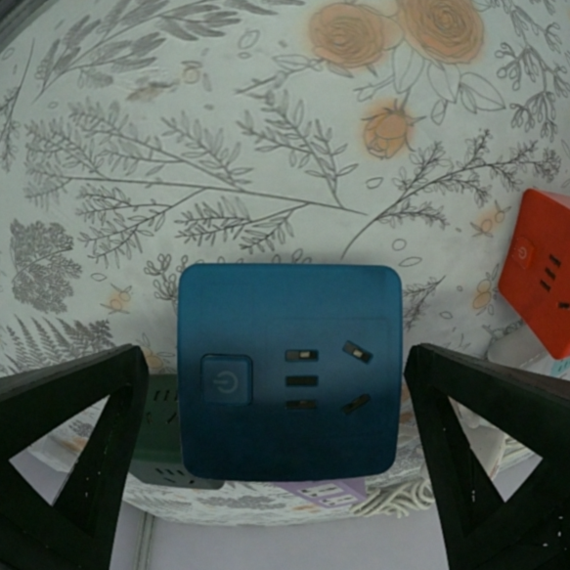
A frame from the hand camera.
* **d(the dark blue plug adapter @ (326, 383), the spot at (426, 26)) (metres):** 0.127
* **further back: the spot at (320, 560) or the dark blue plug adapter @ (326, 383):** spot at (320, 560)
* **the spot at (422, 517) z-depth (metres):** 0.376
